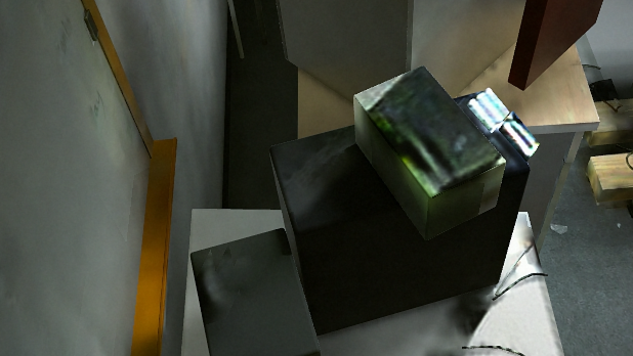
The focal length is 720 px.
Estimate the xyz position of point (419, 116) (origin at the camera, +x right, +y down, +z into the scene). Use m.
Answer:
(0.156, -0.094, 1.087)

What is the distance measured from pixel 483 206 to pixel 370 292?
0.343 meters

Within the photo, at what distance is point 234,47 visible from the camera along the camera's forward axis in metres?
3.005

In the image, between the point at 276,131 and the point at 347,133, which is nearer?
the point at 347,133

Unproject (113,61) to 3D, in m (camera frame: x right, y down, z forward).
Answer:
(-0.366, -0.209, 1.292)

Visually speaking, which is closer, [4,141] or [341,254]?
[4,141]

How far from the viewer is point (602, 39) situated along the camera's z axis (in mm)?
2873

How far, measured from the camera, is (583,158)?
2.543 metres

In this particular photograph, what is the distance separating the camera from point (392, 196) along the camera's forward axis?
1.149 meters

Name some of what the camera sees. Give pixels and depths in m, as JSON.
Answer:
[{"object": "dark grey box", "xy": [269, 299], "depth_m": 1.101}, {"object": "red rectangular block", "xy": [563, 27], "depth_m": 1.399}]

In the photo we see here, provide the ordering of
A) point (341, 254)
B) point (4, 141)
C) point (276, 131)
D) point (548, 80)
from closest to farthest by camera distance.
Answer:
1. point (4, 141)
2. point (341, 254)
3. point (548, 80)
4. point (276, 131)

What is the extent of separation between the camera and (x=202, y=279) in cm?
113.0

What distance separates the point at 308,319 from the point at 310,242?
5.24 inches

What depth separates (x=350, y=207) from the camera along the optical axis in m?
1.143

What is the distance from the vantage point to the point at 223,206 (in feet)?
8.025

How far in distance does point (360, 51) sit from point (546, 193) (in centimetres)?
64.3

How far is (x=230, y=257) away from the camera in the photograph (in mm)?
1150

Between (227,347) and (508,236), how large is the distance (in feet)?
1.875
